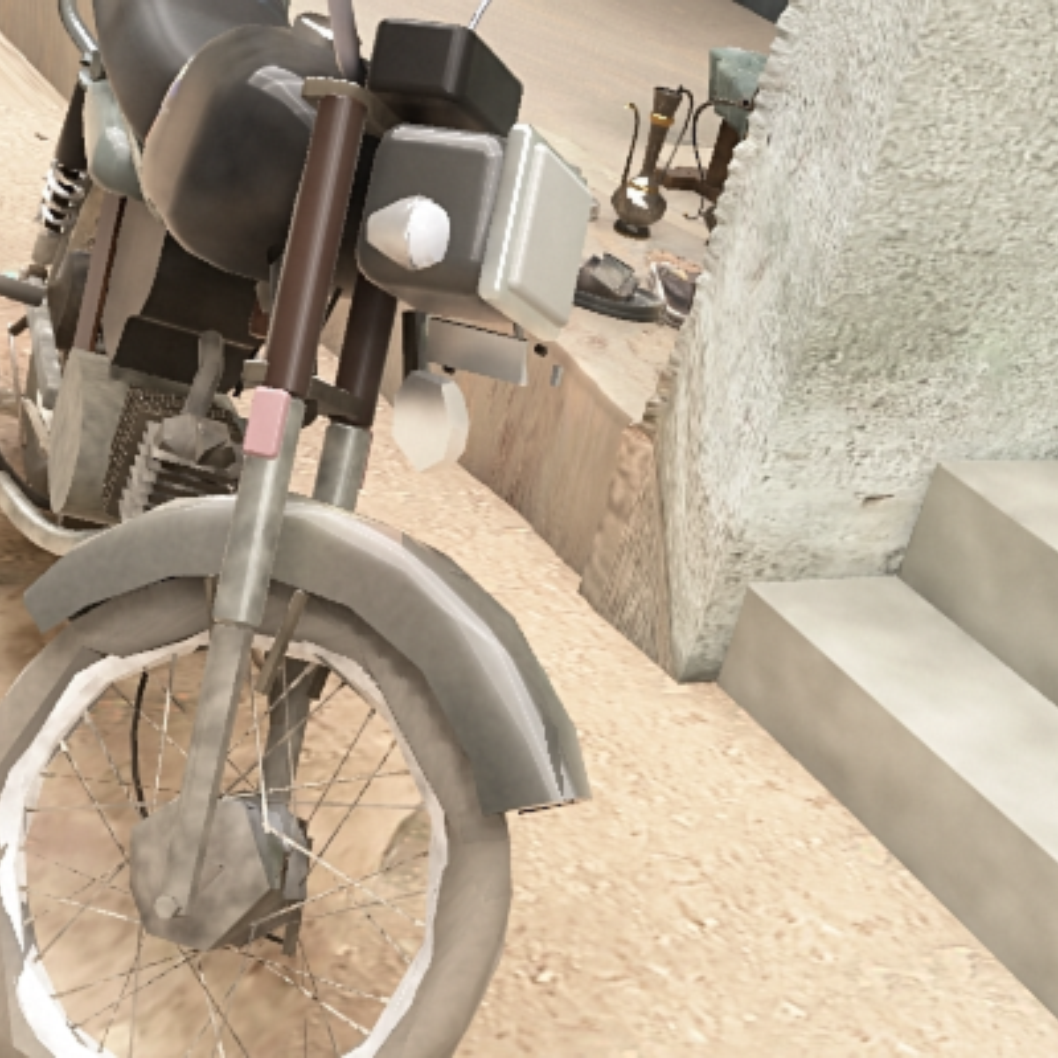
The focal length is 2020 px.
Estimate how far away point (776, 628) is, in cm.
276.6
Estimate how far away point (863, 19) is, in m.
2.59
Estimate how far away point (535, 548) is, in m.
3.16
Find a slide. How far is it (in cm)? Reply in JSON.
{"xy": [617, 292], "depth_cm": 334.5}
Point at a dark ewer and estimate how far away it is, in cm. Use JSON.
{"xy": [638, 210], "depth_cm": 376.7}
